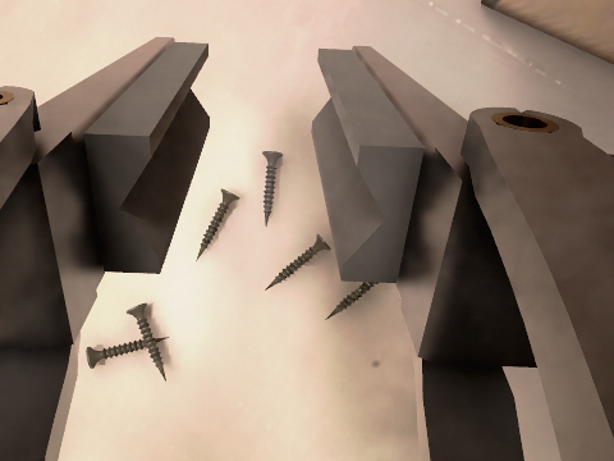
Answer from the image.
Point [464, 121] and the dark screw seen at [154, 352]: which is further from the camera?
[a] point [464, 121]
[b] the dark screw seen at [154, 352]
b
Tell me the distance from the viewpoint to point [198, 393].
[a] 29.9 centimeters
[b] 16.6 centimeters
b
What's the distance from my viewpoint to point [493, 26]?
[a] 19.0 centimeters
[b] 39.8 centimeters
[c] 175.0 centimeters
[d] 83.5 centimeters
a
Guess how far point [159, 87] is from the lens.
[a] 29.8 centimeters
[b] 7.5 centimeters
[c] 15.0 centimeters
b
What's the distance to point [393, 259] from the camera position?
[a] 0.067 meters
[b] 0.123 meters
a
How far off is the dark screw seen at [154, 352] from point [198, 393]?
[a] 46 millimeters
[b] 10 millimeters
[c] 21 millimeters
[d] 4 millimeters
c
